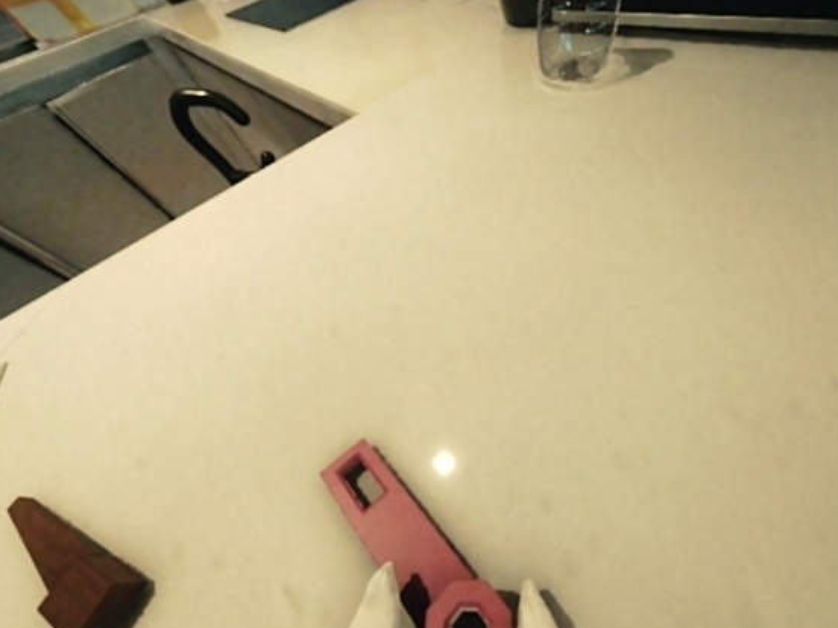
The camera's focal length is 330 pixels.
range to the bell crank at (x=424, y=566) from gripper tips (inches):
0.6
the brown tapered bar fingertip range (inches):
5.0
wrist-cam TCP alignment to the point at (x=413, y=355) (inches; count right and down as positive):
-1.0, -1.5
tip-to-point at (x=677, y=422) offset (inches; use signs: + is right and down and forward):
3.3, -1.1, 1.6
